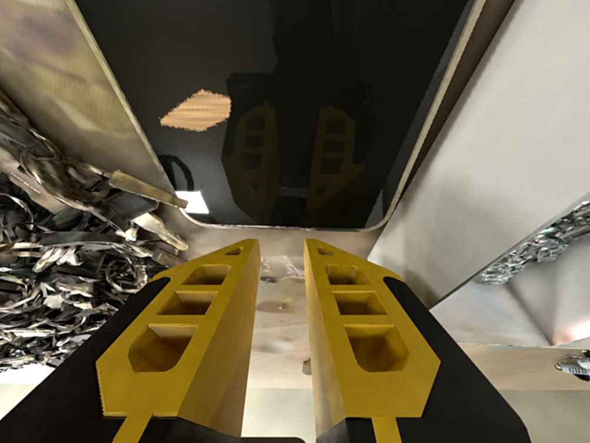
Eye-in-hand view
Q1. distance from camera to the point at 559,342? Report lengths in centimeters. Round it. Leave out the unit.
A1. 10

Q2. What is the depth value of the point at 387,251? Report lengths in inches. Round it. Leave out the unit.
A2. 4

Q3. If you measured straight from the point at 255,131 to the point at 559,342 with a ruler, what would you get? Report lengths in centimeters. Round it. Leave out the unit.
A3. 16

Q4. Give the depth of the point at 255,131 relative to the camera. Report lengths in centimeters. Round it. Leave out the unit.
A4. 6

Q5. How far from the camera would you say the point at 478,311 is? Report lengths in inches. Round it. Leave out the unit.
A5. 4

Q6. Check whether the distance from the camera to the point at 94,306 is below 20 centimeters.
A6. yes

